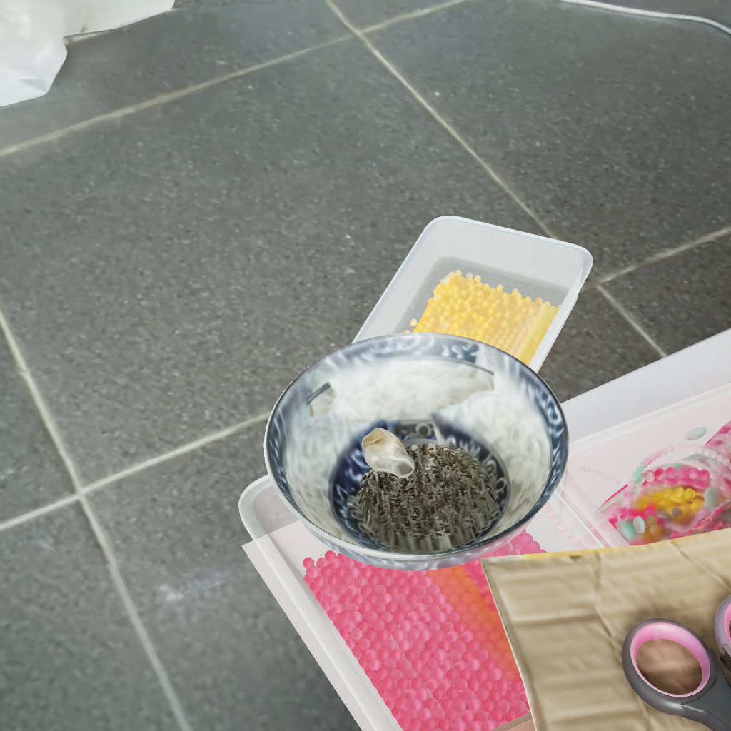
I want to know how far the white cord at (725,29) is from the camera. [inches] about 50.3 in
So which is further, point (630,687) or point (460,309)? point (460,309)
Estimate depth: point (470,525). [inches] about 22.6 in
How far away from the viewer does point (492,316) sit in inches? about 40.6 in
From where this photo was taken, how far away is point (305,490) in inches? about 22.8 in
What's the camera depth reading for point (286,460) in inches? about 22.6 in
